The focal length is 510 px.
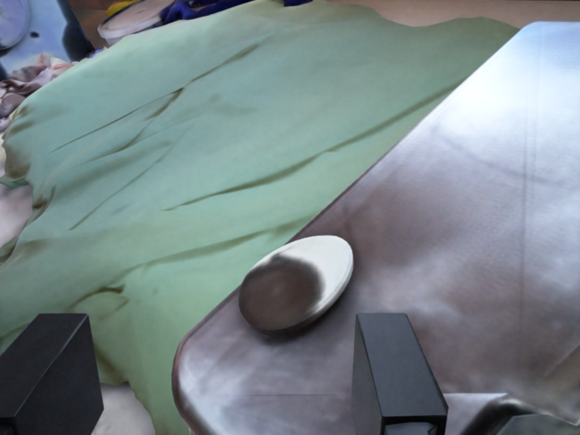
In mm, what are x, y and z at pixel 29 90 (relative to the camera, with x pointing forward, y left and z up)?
(684, 350, 170)

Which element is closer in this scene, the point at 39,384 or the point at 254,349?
the point at 39,384

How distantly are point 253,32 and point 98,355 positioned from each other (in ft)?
1.416

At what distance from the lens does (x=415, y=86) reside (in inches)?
15.14

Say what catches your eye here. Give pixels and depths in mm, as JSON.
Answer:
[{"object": "brown white oval disc", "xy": [298, 286], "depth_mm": 137}]

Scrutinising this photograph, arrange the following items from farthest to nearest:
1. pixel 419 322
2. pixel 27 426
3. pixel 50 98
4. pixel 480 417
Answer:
pixel 50 98, pixel 419 322, pixel 480 417, pixel 27 426

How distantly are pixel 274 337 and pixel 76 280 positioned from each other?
0.199 metres

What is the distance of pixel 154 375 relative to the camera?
247mm

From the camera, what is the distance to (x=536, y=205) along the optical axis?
14.4 cm

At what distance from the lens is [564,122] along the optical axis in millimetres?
166

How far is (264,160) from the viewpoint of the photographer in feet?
1.139

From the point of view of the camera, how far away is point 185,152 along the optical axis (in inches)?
16.21

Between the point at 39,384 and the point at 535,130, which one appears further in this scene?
the point at 535,130

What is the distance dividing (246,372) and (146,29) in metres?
0.791

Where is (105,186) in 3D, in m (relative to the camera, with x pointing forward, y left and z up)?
(0.397, 0.144, 0.025)

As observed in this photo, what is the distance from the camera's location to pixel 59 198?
1.338ft

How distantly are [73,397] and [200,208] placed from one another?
0.809ft

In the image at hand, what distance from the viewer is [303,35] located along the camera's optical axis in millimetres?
536
